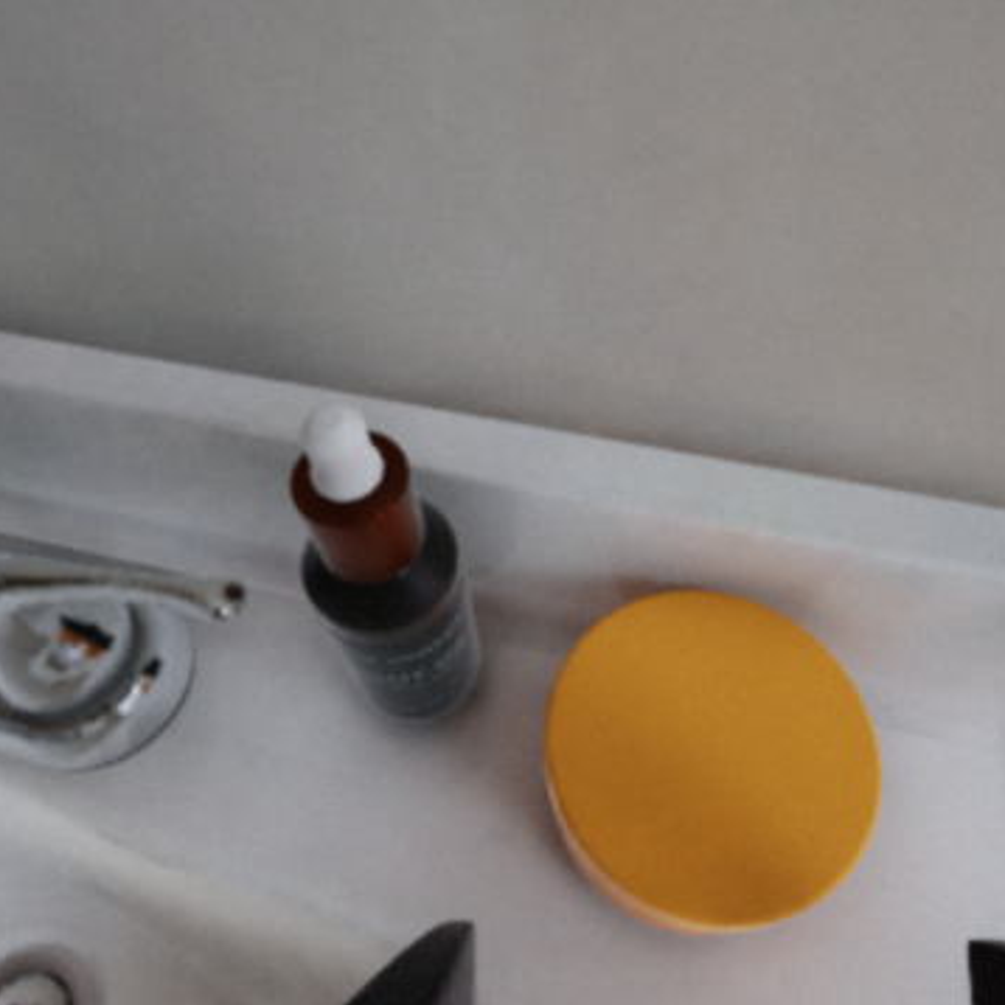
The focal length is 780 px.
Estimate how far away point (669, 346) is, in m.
0.174
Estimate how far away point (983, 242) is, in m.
0.136
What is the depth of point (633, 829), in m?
0.163
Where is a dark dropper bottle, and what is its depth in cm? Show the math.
Location: (430, 658)
Endpoints: (333, 642), (468, 589)
Apparent size = sqrt((468 - 333)**2 + (642 - 589)**2) = 145 px
True size ~ 3.2 cm
Distance from the camera = focal length * true size / apparent size = 780 * 3.2 / 145 = 17.2 cm
